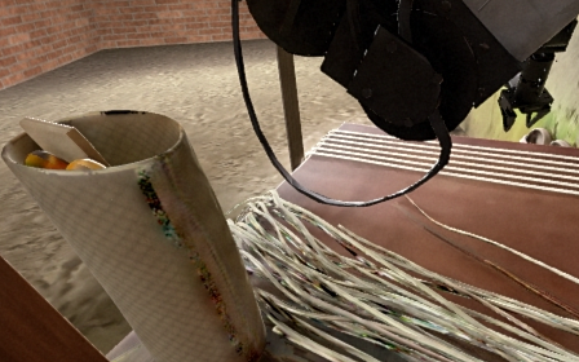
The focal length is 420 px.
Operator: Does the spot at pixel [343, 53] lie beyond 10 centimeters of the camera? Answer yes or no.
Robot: yes
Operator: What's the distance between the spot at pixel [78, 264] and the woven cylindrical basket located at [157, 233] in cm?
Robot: 116.6
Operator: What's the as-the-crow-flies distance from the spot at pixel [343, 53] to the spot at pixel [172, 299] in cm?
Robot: 12.8
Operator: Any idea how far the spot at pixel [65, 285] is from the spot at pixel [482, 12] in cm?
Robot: 118.9
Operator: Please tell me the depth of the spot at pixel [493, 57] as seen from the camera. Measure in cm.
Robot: 16.0
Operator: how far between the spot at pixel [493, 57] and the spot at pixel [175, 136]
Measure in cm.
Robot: 13.9
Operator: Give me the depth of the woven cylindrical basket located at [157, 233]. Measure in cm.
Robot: 16.6
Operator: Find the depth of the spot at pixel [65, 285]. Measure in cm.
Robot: 112.8
